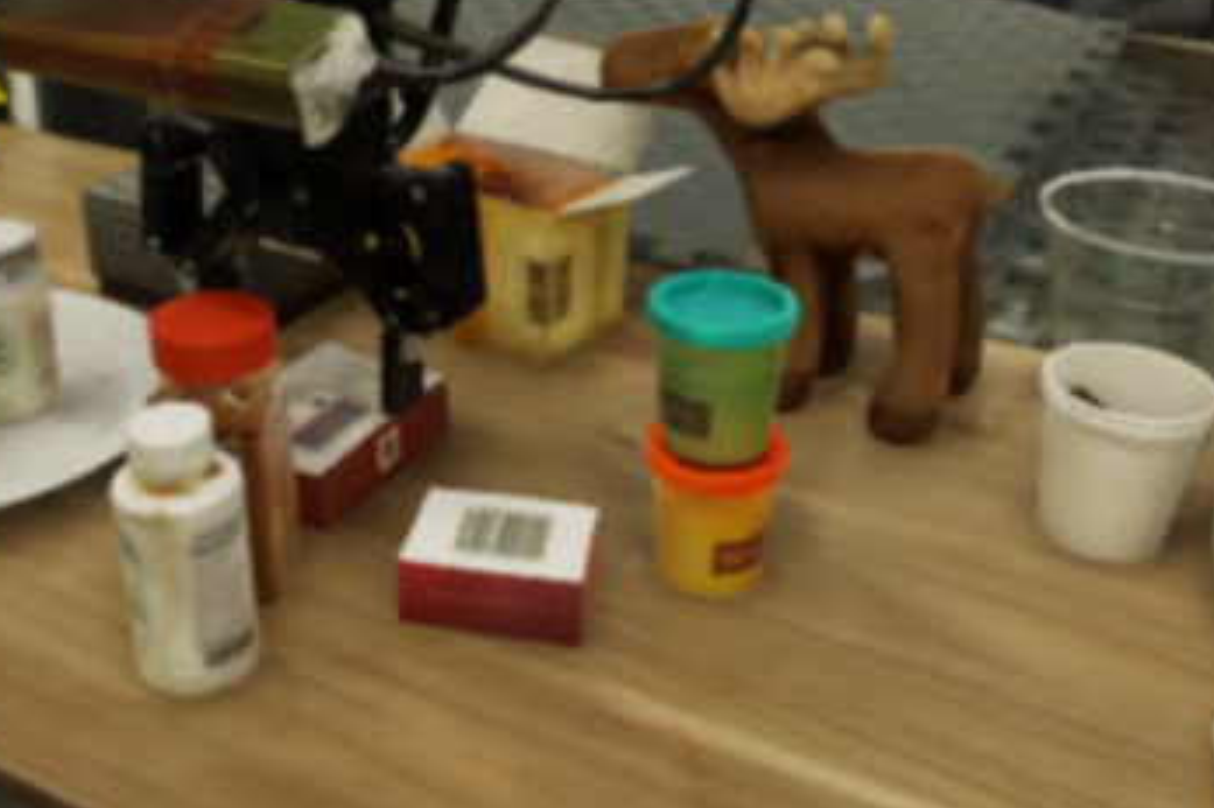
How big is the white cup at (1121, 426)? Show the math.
Physical span ≈ 8.4 cm
Edge pixels: (1090, 555), (1142, 346)
Span in the image = √((1142 − 1090)² + (555 − 346)²) = 215 px
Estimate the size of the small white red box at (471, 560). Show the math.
Physical span ≈ 6.8 cm
Edge pixels: (402, 551), (594, 578)
Span in the image = √((594 − 402)² + (578 − 551)²) = 194 px
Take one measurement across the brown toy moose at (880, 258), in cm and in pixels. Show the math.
Physical span ≈ 17.0 cm
Edge pixels: (769, 36), (950, 398)
Span in the image = √((950 − 769)² + (398 − 36)²) = 405 px
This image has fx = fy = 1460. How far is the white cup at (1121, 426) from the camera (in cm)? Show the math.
Distance from the camera = focal length × physical span / span in the image = 1460 × 8.4 / 215 = 57.0 cm
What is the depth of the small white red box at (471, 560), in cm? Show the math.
Distance from the camera = focal length × physical span / span in the image = 1460 × 6.8 / 194 = 51.2 cm
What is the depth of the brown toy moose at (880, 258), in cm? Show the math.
Distance from the camera = focal length × physical span / span in the image = 1460 × 17.0 / 405 = 61.3 cm
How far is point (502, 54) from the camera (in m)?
0.40
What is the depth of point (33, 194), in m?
0.91
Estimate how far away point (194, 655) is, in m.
0.48
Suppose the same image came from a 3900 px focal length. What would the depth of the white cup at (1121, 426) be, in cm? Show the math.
Distance from the camera = focal length × physical span / span in the image = 3900 × 8.4 / 215 = 152.4 cm
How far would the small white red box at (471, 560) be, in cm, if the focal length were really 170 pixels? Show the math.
Distance from the camera = focal length × physical span / span in the image = 170 × 6.8 / 194 = 6.0 cm
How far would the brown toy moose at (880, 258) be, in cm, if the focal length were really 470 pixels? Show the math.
Distance from the camera = focal length × physical span / span in the image = 470 × 17.0 / 405 = 19.7 cm
